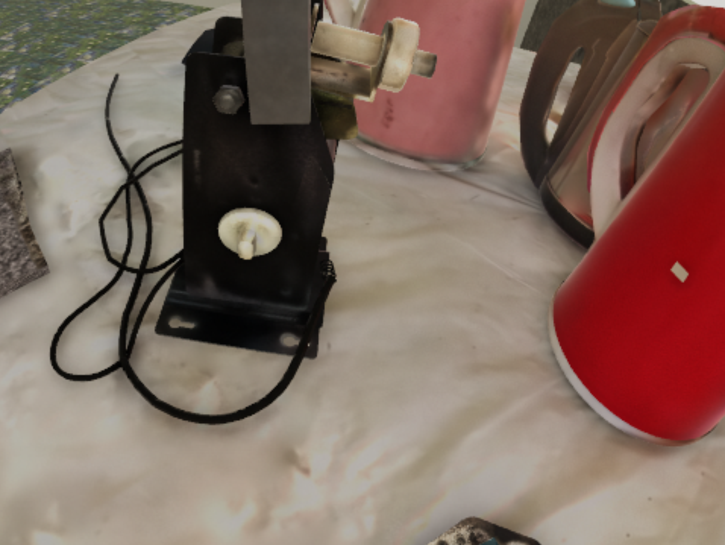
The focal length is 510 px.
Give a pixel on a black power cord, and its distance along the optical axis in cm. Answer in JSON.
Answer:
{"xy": [278, 393], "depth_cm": 24.3}

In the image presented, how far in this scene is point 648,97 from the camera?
0.294 m

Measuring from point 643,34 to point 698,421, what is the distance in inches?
12.18

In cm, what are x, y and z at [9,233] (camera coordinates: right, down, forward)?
(-24.8, -2.6, 29.5)

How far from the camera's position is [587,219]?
42.1 centimetres

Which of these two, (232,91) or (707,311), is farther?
(707,311)

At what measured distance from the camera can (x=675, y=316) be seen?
0.803ft

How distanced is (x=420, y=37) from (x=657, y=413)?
341 mm

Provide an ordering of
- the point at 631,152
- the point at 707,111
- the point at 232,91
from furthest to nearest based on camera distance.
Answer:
the point at 631,152 > the point at 707,111 > the point at 232,91

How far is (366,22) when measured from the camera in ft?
1.394

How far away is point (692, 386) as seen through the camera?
252mm

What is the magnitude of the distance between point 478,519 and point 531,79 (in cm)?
39.4

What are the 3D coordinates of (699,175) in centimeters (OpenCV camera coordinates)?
(18.0, -5.2, 22.4)

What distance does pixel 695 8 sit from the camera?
242 millimetres

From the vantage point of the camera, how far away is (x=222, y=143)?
226 mm

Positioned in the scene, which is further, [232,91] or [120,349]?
[120,349]

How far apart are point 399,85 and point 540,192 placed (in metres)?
0.311

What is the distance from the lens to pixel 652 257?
255mm
